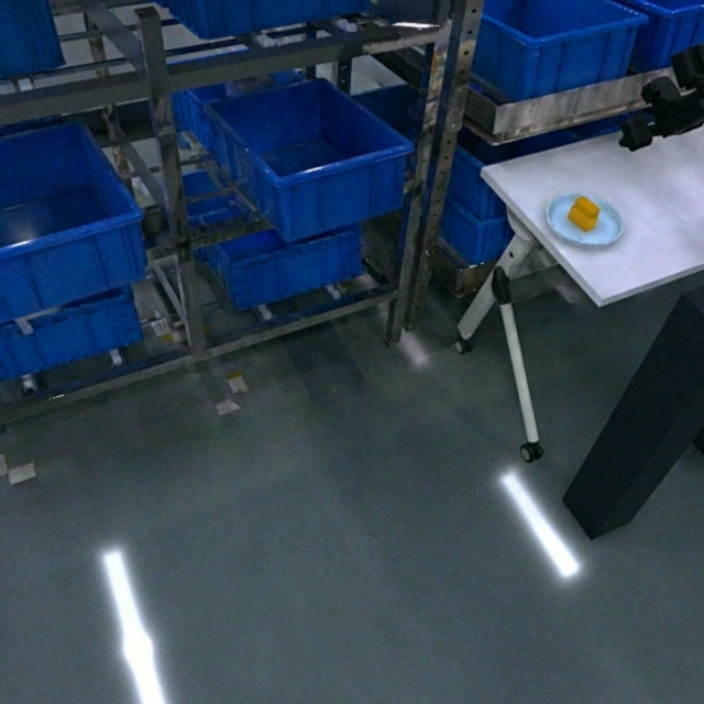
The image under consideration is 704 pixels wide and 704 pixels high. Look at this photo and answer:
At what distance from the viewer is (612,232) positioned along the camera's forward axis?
1738mm

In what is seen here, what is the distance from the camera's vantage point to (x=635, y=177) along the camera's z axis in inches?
74.30

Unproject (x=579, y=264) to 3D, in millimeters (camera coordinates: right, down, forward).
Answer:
(519, -200, 1666)

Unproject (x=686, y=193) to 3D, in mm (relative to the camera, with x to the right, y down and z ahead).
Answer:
(855, -406, 1861)

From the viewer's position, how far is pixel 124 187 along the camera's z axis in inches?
61.10

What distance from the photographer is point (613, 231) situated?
174.1cm

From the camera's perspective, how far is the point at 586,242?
5.609ft

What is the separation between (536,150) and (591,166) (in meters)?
0.40

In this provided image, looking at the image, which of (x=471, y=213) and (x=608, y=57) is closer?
(x=608, y=57)

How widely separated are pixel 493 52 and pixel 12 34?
3.597 ft

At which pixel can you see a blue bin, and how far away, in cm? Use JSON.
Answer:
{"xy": [312, 164], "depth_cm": 197.9}

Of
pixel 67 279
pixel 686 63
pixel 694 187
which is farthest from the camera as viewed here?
pixel 694 187

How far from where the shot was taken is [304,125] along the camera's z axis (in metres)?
2.04

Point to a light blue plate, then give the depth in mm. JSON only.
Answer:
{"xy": [562, 206], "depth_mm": 1788}

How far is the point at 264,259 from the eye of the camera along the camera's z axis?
209.1 centimetres

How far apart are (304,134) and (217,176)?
2.036 ft

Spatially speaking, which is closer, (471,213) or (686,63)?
(686,63)

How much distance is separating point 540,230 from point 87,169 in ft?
3.74

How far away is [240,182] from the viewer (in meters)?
1.86
